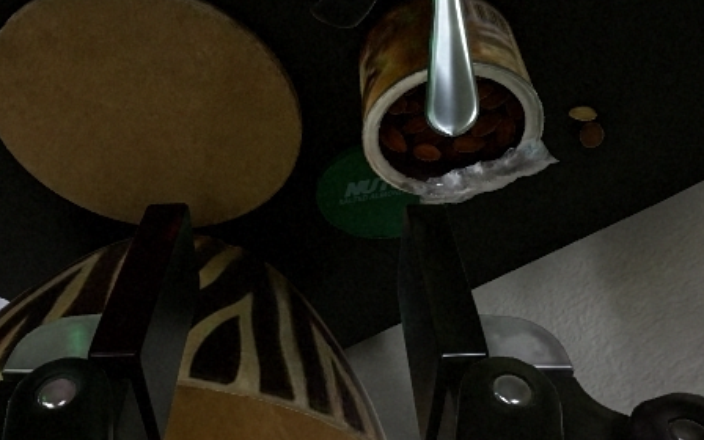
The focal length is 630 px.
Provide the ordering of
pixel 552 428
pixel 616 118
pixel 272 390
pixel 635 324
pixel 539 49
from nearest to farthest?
pixel 552 428 < pixel 272 390 < pixel 539 49 < pixel 616 118 < pixel 635 324

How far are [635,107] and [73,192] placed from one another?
35.3 centimetres

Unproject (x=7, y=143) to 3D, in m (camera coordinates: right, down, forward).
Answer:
(-0.211, -0.047, 0.370)

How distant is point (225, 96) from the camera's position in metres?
0.347

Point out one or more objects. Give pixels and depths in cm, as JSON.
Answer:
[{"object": "spoon", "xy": [450, 43], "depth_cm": 18.2}, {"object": "round tan board", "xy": [209, 106], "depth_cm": 35.2}]

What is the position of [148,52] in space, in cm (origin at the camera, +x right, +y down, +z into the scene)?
(-10.8, -8.9, 32.4)

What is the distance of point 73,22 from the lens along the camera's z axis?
309 millimetres

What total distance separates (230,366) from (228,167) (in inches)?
5.27

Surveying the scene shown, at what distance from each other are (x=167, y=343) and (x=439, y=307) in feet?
0.140

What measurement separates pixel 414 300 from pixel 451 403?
23 mm

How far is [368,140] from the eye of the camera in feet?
1.005

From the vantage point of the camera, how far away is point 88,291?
1.104 feet

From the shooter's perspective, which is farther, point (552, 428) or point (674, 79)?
point (674, 79)

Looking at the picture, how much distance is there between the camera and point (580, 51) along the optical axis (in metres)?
0.342

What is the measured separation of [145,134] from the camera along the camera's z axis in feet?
1.204

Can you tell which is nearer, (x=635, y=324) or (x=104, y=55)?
(x=104, y=55)

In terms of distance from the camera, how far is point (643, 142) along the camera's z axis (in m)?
0.394

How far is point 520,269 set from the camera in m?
0.488
